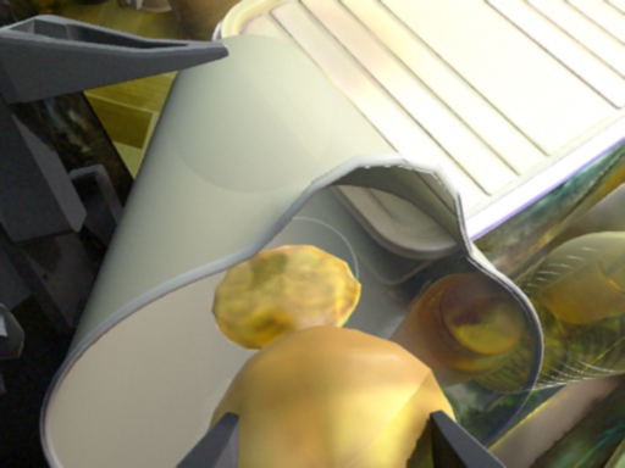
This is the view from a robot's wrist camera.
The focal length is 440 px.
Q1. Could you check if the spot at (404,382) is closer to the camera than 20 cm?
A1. Yep.

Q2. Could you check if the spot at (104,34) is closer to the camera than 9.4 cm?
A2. Nope.

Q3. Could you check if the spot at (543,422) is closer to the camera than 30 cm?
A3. Nope.

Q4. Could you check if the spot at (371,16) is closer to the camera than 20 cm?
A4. Nope.

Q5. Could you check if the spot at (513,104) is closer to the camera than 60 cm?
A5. Yep.

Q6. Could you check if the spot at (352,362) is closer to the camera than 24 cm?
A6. Yep.

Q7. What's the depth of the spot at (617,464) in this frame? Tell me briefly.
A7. Roughly 23.3 cm.

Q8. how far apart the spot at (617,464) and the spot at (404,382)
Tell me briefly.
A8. About 21.6 cm.

